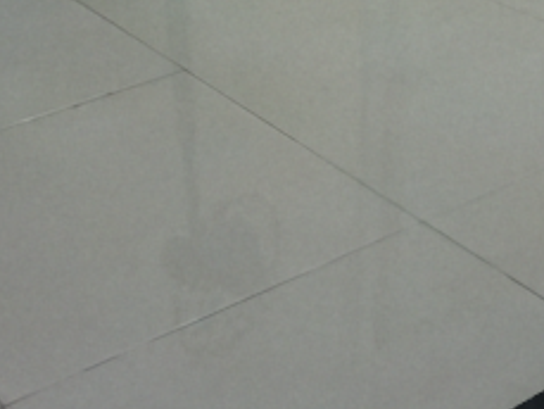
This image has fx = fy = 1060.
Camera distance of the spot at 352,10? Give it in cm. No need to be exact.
133
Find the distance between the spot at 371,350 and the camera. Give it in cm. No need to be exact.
79
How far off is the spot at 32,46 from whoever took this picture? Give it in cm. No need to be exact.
128
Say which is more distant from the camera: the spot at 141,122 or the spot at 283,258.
spot at 141,122
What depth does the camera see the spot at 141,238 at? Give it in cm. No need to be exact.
92
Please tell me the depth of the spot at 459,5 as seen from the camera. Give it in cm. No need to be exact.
133
